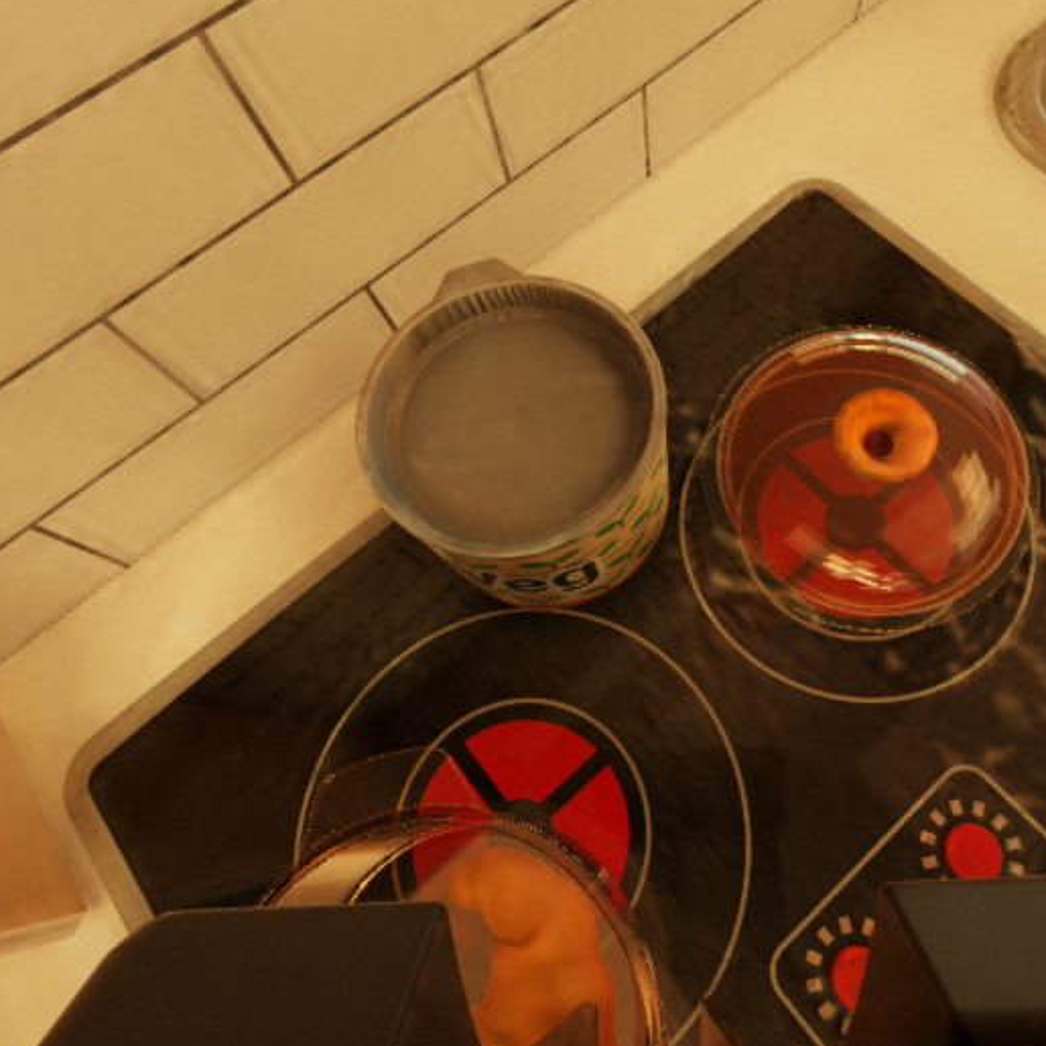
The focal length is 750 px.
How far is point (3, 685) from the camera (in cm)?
20.4
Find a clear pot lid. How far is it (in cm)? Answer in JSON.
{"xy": [841, 486], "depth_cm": 18.6}
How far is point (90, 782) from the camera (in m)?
0.19
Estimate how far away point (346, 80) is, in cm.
15.5
